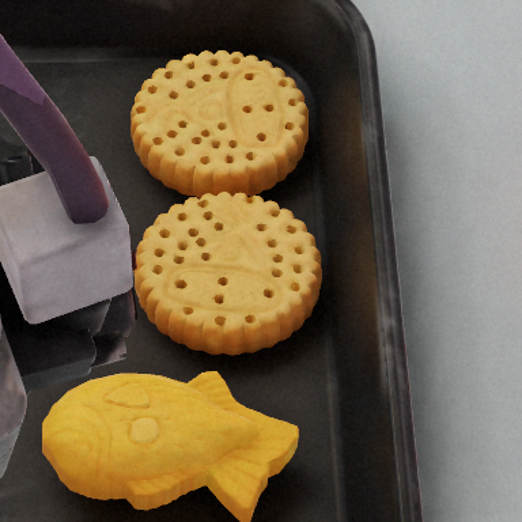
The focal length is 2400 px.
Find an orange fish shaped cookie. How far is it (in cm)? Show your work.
Location: (169, 450)
Endpoints: (42, 424), (293, 454)
Size in the image = √((293 - 42)² + (454 - 424)²) = 253 px
True size ≈ 6.1 cm
Depth = focal length · true size / size in the image = 2400 · 6.1 / 253 = 57.9 cm
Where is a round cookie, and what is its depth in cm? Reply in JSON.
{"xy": [233, 283], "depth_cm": 61.5}
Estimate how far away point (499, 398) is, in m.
0.611
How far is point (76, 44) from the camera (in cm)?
68.1
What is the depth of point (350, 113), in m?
0.645
